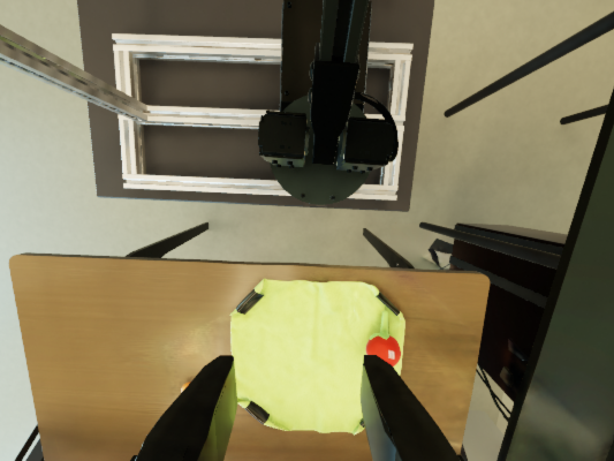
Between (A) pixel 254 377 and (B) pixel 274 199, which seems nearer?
(B) pixel 274 199

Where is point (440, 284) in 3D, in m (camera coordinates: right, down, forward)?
(0.221, 0.088, 0.378)

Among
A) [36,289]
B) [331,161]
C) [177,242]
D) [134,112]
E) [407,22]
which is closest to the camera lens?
[331,161]

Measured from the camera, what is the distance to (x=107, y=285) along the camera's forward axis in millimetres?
377

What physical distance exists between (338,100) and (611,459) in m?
0.98

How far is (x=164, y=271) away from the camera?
0.37 metres

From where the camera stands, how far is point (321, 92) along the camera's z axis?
0.13 meters

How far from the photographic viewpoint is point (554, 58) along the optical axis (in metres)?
0.57

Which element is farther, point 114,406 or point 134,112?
point 114,406

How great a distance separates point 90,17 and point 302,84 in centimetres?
31.9

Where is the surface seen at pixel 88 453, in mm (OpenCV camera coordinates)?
(-427, 435, 433)

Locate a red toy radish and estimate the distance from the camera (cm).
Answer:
(374, 346), 35.3 cm

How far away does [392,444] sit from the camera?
0.07 meters

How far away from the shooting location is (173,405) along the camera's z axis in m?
0.07

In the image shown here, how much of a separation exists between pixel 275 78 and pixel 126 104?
7.41 inches

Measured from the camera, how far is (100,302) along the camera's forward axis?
382mm

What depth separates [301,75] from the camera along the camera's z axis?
0.23 m

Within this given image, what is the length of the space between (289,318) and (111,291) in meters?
0.31
